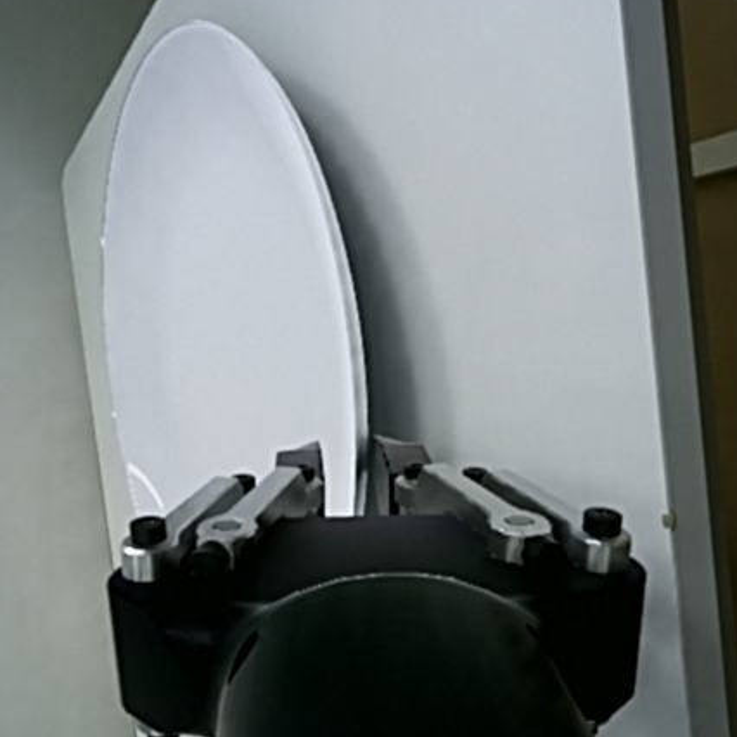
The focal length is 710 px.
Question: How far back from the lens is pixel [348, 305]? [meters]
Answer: 0.216 meters

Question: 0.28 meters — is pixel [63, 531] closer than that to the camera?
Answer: nope

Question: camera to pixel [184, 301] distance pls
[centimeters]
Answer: 39.7 centimeters

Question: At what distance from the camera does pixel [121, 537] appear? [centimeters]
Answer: 61.6 centimeters

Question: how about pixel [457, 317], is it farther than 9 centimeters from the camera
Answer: yep

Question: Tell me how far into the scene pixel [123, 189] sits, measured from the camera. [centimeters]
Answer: 41.6 centimeters

